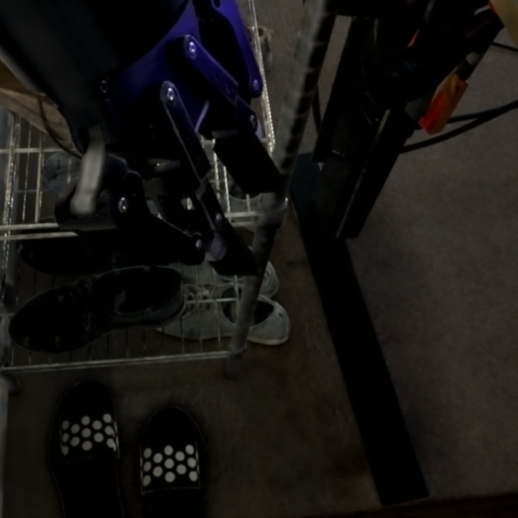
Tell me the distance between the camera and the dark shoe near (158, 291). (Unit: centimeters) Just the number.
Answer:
101.1
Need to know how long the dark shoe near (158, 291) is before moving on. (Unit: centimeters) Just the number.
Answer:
27.8
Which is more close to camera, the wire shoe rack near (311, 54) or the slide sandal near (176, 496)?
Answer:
wire shoe rack
